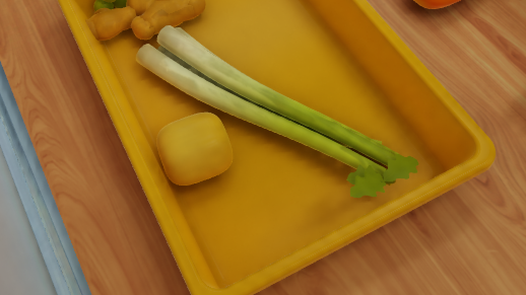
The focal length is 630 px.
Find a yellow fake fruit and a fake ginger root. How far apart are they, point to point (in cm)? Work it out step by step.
Yellow fake fruit: pixel (200, 160), depth ≈ 52.7 cm
Fake ginger root: pixel (141, 16), depth ≈ 64.9 cm
Offset in the image plane ≈ 14.0 cm
Depth offset = 64.9 - 52.7 = 12.2 cm
Distance = sqrt(offset in the image plane^2 + depth offset^2) = sqrt(14.0^2 + 12.2^2) = 18.6 cm
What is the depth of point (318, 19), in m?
0.647
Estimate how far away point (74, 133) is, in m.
0.616
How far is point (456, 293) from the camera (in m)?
0.481
